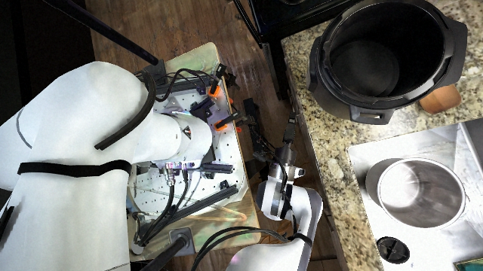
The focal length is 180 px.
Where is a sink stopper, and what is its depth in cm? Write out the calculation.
Pixel: (394, 251)
Opposite edges: (387, 261), (398, 239)
Apparent span = √((398 − 387)² + (261 − 239)²) = 25 px
True span ≈ 8.4 cm
Depth = focal length × true span ÷ apparent span = 180 × 8.4 ÷ 25 = 60.5 cm
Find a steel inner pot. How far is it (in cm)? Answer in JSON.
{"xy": [417, 190], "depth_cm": 60.8}
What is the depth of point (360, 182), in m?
0.655
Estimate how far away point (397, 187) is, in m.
0.623
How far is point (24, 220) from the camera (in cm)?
16.4
